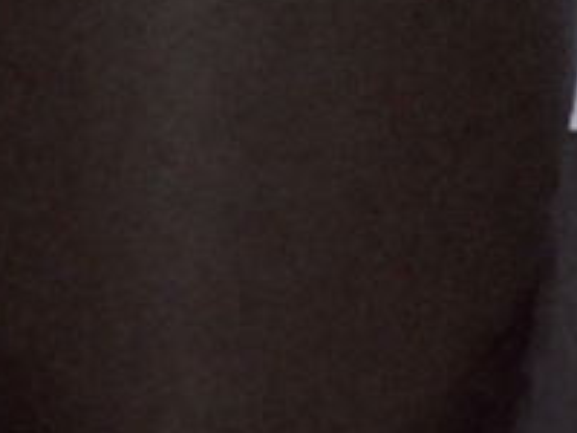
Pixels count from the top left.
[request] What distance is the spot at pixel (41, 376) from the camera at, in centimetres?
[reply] 5
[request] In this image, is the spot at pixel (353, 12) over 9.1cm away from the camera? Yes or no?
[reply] no
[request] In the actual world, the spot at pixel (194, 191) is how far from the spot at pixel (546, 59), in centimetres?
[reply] 1
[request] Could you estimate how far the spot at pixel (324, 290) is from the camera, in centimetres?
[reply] 5
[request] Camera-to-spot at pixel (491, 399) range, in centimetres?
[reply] 5
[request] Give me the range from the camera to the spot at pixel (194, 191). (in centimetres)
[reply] 4
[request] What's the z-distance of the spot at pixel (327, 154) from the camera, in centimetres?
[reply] 4
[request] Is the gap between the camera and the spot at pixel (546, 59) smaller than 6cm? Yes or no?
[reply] yes
